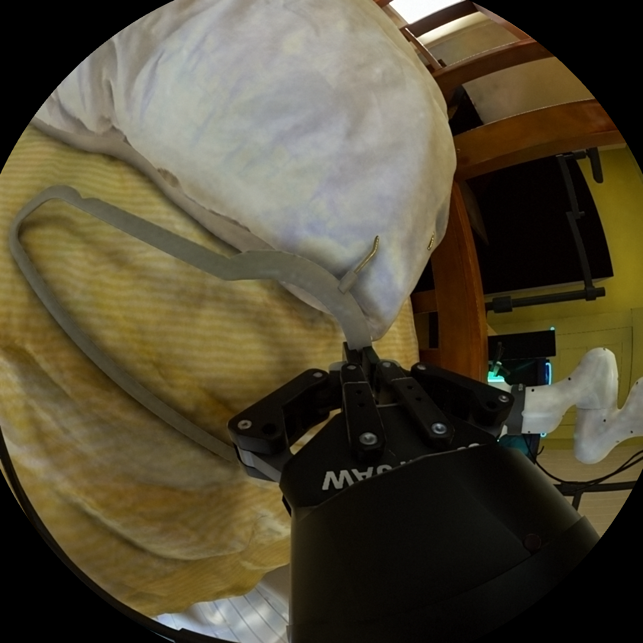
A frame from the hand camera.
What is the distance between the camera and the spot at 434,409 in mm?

81 millimeters

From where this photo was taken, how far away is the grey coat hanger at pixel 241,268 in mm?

123 millimeters

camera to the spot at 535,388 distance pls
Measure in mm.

378 millimeters

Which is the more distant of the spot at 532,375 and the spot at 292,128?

The spot at 532,375

